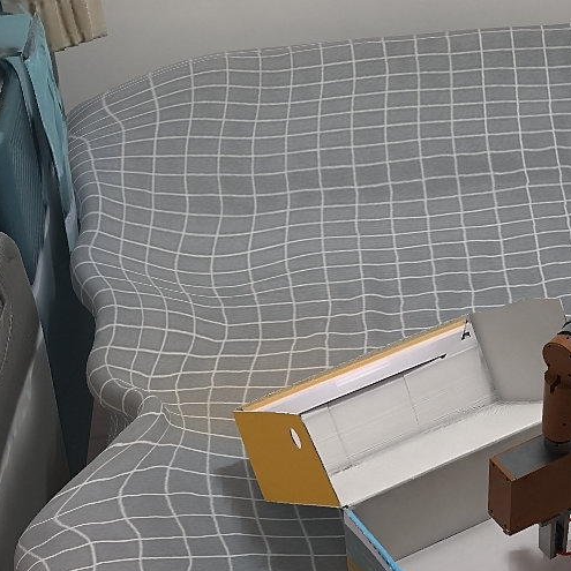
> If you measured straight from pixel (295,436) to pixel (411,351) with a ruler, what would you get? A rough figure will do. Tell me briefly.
Approximately 0.2 metres.
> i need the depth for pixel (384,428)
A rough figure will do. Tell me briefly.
About 2.8 metres from the camera.
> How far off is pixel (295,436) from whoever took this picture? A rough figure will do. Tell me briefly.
2.7 metres from the camera.
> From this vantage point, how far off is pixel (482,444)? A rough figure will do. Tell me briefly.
That's 2.6 metres.
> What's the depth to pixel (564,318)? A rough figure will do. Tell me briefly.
Its depth is about 2.6 metres.
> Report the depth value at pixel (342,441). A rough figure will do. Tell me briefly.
Its depth is about 2.7 metres.
